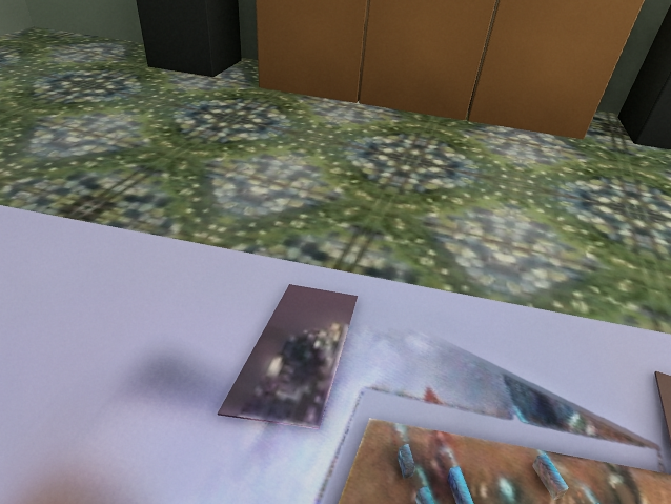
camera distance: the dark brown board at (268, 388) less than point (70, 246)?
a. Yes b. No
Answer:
a
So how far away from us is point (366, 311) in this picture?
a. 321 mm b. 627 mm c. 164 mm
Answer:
a
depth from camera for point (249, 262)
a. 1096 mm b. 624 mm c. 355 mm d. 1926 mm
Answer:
c
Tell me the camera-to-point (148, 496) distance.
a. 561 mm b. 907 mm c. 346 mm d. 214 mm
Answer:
d
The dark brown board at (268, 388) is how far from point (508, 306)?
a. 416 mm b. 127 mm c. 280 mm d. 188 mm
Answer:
d
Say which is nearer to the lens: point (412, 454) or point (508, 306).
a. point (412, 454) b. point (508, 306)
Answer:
a
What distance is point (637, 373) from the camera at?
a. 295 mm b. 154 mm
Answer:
a
